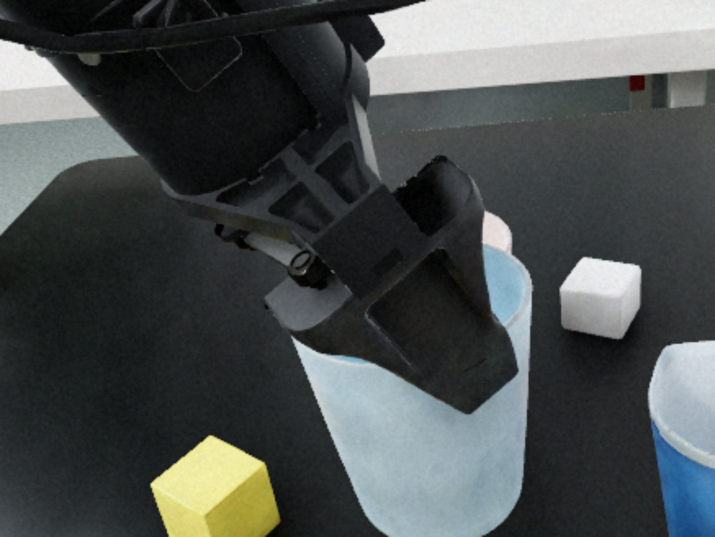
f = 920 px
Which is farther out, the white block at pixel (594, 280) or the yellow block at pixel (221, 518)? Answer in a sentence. Given the white block at pixel (594, 280) and the yellow block at pixel (221, 518), the farther one from the lens is the white block.
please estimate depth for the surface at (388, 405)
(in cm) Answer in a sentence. The distance between the lens and the surface at (388, 405) is 26.2 cm.
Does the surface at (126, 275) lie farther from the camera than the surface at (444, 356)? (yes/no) Yes
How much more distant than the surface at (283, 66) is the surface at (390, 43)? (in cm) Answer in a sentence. With the surface at (283, 66) set to zero depth, the surface at (390, 43) sits at 60.8 cm.
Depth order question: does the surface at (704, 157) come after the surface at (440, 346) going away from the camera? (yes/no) Yes
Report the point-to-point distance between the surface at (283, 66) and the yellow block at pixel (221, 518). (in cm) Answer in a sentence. Measured point to point, the surface at (283, 66) and the yellow block at pixel (221, 518) are 21.6 cm apart.
